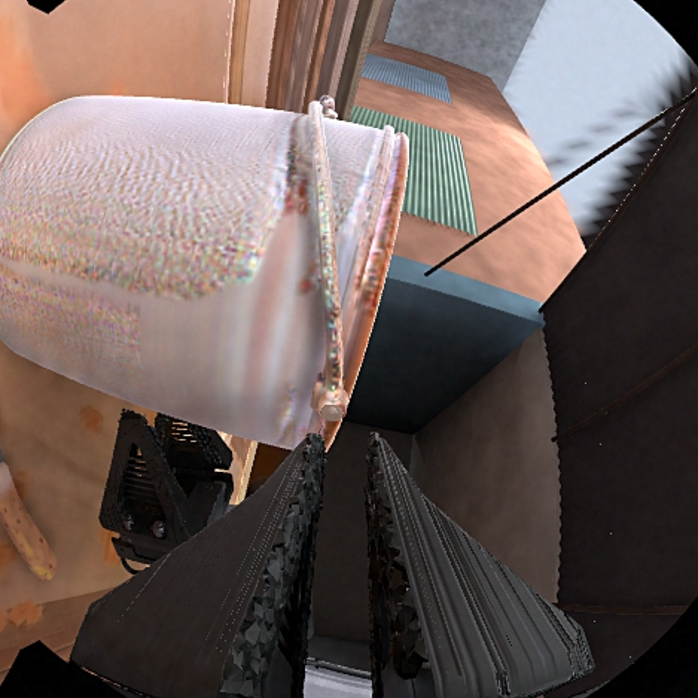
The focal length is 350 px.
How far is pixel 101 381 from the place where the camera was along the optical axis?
13.3 cm

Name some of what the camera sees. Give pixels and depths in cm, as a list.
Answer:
- white bucket (240, 299): 10.6 cm

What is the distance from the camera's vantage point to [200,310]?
106 mm

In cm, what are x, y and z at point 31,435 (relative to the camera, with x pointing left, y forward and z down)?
(20.8, 16.2, 5.9)

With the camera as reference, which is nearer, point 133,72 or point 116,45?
point 116,45

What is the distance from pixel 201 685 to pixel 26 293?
15.6 cm

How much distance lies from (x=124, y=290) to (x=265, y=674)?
116mm

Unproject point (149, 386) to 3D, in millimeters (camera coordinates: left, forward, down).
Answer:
(80, 126, 15)

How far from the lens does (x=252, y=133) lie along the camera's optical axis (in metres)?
0.11

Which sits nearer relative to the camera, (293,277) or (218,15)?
(293,277)

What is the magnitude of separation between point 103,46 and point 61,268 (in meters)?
0.15

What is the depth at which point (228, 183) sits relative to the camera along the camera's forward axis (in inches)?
4.02

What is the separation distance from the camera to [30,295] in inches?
4.09

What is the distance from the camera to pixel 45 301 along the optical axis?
105 millimetres

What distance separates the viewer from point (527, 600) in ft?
0.11

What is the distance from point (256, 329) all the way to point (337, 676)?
0.33 m

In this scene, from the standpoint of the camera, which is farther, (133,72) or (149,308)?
(133,72)

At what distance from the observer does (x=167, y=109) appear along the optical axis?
0.11m
